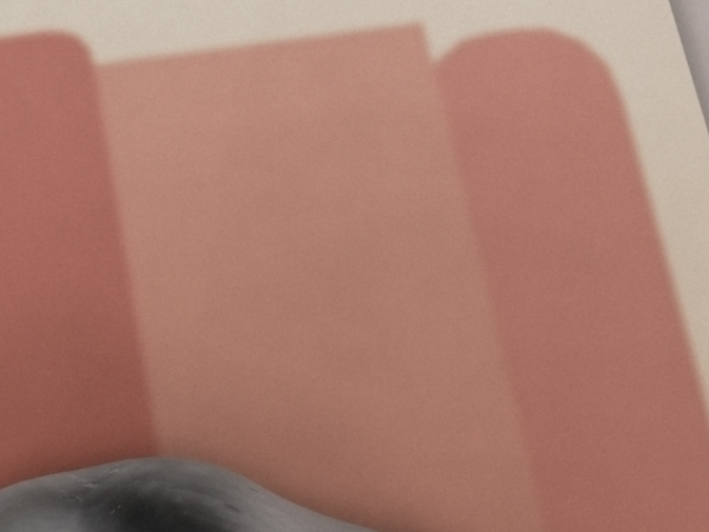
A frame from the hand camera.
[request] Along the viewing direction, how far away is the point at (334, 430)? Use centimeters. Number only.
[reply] 11.1
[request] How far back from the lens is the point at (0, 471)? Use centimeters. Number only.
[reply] 10.9
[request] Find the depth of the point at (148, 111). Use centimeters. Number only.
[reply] 11.8
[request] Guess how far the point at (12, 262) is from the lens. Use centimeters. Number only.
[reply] 11.4
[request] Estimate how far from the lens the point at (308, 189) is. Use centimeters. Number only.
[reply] 11.7
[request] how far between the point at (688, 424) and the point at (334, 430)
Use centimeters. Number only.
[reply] 3.2
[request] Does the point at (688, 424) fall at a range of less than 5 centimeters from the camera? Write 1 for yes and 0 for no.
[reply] 0
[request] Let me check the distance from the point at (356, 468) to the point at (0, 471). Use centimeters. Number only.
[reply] 3.1
